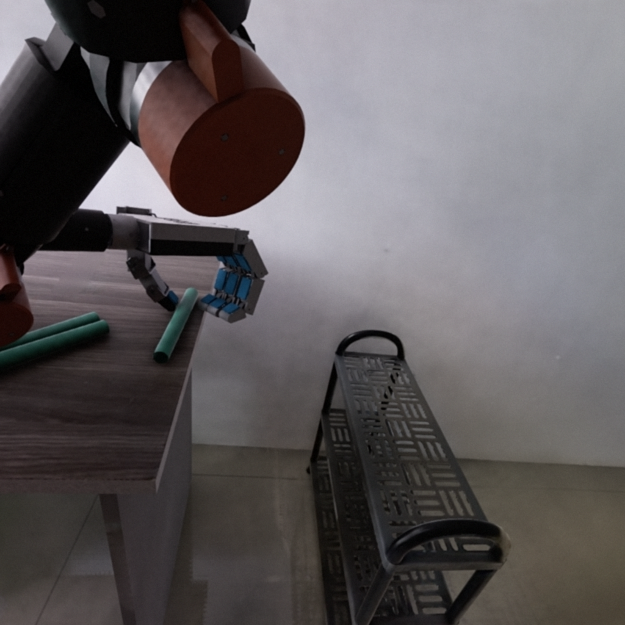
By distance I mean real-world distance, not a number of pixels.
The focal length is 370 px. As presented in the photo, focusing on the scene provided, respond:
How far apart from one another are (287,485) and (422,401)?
56.1cm

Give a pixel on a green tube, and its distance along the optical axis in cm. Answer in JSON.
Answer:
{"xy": [8, 355], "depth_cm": 41.4}

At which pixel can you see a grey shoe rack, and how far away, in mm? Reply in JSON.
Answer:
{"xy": [477, 526], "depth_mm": 539}

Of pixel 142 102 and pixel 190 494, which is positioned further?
pixel 190 494

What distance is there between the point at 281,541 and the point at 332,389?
0.439m

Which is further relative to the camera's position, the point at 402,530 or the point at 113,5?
the point at 402,530

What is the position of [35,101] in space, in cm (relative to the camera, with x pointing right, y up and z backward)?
(-17.3, 13.2, -23.1)

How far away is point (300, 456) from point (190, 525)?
1.322ft

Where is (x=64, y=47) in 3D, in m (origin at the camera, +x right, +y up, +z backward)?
(-0.152, 0.163, -0.228)

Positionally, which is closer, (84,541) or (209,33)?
(209,33)

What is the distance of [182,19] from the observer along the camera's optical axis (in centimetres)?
15.4

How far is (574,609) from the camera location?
99.3 cm

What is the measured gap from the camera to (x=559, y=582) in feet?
3.443

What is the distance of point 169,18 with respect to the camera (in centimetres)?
15.5

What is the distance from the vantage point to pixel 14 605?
81.8cm

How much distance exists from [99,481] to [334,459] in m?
0.728

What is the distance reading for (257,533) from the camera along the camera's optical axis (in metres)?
1.036

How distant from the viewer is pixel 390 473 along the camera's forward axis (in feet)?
4.215

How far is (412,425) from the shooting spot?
0.820 m
